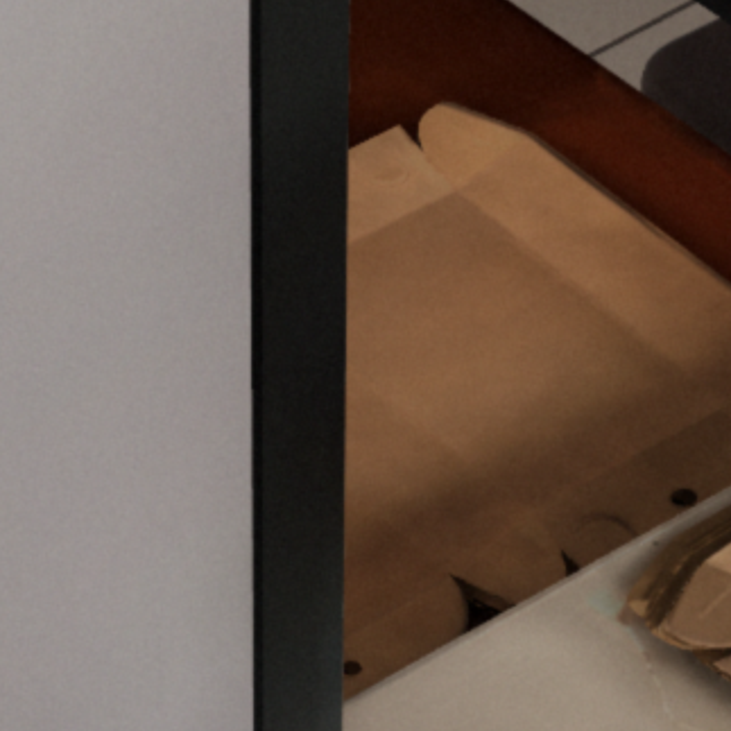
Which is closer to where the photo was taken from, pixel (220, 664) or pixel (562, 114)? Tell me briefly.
I'd say pixel (220, 664).
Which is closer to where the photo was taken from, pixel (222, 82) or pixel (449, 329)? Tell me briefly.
I'd say pixel (222, 82).
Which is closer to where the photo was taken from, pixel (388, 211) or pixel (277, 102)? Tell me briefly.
I'd say pixel (277, 102).
